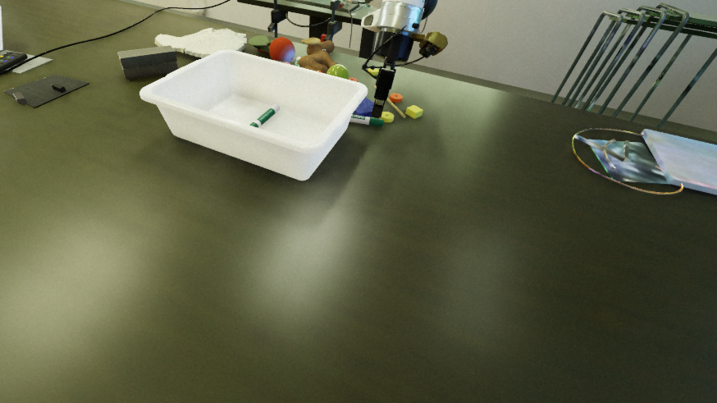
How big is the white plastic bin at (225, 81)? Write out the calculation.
True span ≈ 36.2 cm
Edges: (168, 74), (341, 135)
Apparent span = sqrt((341 - 168)^2 + (135 - 74)^2) = 183 px
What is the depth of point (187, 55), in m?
0.99
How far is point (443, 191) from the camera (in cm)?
61.7
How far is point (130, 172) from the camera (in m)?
0.59
